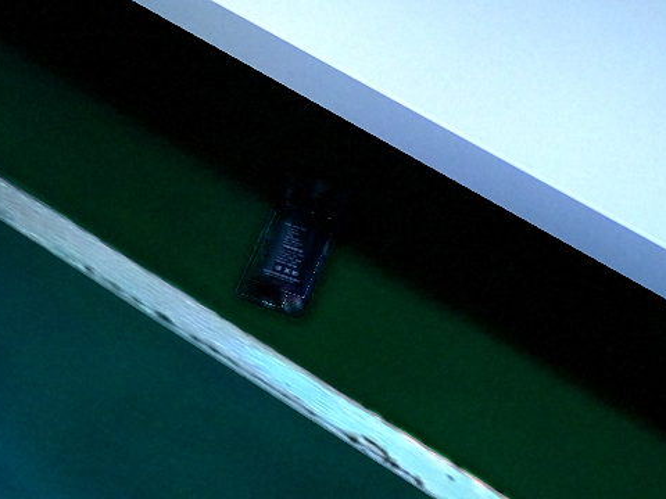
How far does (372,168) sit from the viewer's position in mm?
1033

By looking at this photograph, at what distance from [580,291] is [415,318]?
0.174m

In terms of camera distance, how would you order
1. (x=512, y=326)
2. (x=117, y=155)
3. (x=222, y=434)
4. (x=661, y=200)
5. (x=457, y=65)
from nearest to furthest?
(x=661, y=200), (x=457, y=65), (x=222, y=434), (x=512, y=326), (x=117, y=155)

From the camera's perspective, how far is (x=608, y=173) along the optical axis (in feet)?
1.669

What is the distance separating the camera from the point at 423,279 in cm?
96.9

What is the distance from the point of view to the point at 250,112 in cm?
105.9

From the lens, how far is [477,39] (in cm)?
55.0

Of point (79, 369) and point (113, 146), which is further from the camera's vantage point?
point (113, 146)

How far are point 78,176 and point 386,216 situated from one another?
32.4 centimetres

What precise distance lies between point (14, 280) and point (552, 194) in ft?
2.014

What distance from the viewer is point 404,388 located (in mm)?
909

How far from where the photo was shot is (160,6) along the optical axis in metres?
0.587

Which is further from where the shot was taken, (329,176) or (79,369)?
(329,176)

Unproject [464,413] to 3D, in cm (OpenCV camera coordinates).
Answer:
(12.3, 15.4, 90.1)

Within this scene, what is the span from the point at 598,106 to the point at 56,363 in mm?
582

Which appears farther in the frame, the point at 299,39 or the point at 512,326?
the point at 512,326

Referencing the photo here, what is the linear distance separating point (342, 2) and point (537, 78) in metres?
0.121

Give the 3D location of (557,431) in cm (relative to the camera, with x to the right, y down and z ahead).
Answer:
(21.0, 17.1, 89.8)

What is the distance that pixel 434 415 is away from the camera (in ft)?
2.946

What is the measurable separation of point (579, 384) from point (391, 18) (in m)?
0.498

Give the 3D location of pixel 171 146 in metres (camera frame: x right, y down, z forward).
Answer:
(-0.173, -0.111, 1.030)

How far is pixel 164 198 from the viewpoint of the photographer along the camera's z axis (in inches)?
39.22

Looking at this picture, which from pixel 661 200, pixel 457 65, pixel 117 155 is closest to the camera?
pixel 661 200
